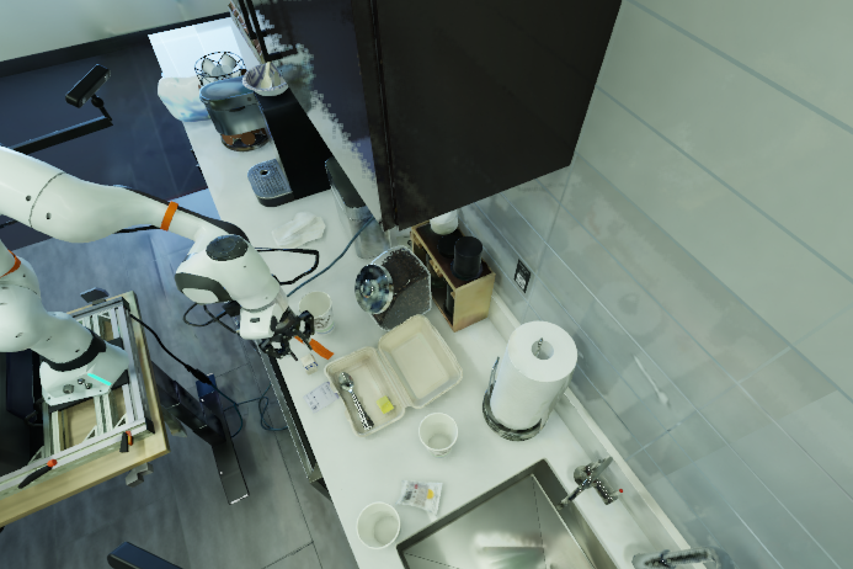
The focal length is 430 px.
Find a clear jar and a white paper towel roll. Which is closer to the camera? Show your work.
Clear jar: at (410, 278), depth ≈ 109.4 cm
White paper towel roll: at (524, 398), depth ≈ 87.9 cm
Compare the depths: 87.9 < 109.4
Answer: white paper towel roll
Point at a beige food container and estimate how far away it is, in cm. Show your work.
Position in the image: (400, 375)
Opposite edges: (343, 403), (447, 345)
Size in pixels = sqrt((447 - 343)^2 + (403 - 345)^2) = 119 px
Real size ≈ 31.3 cm
Depth = focal length * real size / size in pixels = 430 * 31.3 / 119 = 113.1 cm
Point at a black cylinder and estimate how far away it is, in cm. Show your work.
Position in the image: (464, 251)
Opposite edges: (466, 236), (466, 280)
Size in pixels = 280 - 236 = 44 px
Real size ≈ 11.0 cm
Depth = focal length * real size / size in pixels = 430 * 11.0 / 44 = 107.5 cm
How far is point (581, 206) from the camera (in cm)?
72.5
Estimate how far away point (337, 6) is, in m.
0.418
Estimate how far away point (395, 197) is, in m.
0.576
